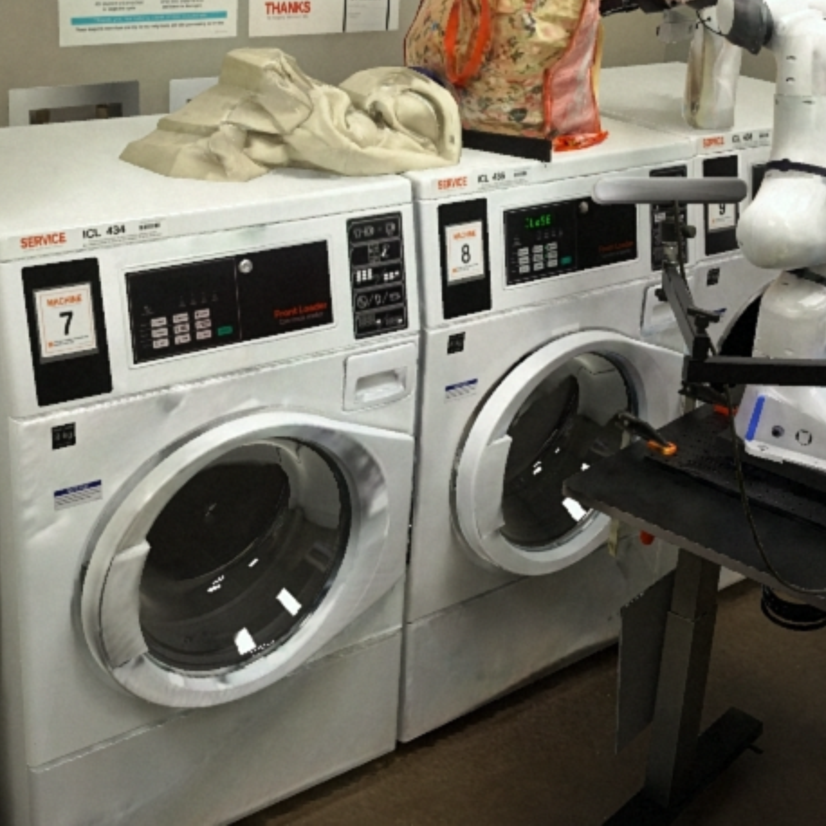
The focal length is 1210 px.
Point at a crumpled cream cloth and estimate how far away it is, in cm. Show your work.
Location: (287, 125)
Endpoints: (169, 114), (459, 114)
Span in the image = 459 - 169 = 290 px
True span ≈ 49.0 cm
Distance = focal length * true span / span in the image = 1210 * 49.0 / 290 = 204.4 cm
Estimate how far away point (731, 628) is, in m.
2.770
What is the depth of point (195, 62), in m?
2.568
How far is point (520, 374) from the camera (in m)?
2.149
